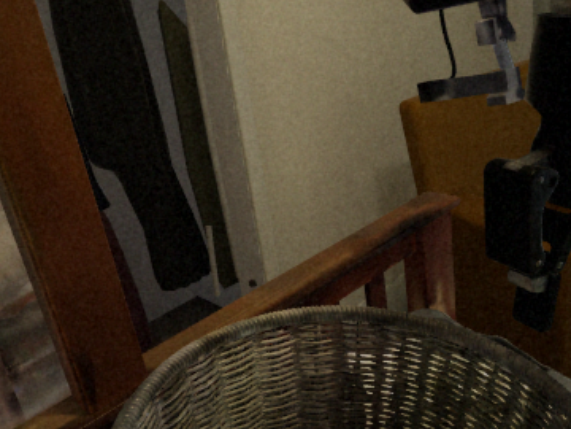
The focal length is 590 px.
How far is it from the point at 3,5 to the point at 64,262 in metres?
0.227

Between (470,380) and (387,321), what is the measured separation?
0.071 meters

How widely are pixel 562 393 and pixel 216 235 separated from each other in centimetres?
150.5

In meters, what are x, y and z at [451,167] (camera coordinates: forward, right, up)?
(1.709, 0.457, 0.129)

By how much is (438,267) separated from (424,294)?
0.161 ft

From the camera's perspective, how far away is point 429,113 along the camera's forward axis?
1.656m

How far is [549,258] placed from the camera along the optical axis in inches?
13.04

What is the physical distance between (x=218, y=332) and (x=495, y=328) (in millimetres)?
1346

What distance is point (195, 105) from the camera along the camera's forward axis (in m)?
1.688

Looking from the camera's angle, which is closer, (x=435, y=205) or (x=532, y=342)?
(x=435, y=205)

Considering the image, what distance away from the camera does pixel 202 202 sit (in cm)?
177.0

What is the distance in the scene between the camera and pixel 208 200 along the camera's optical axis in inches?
70.30

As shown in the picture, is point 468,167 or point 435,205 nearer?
point 435,205

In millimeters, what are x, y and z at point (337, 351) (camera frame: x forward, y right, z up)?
(481, 41, -111)

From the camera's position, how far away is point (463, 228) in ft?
5.245

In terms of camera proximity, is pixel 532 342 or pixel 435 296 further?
pixel 532 342

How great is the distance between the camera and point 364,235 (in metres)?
0.878

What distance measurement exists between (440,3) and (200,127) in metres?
1.145

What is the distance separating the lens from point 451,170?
67.34 inches

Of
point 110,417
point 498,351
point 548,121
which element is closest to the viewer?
point 548,121

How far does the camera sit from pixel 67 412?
589mm

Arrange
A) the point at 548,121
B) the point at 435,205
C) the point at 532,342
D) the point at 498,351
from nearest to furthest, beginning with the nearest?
the point at 548,121 < the point at 498,351 < the point at 435,205 < the point at 532,342

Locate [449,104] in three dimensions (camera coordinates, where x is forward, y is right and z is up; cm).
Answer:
(168.8, 44.6, 30.2)
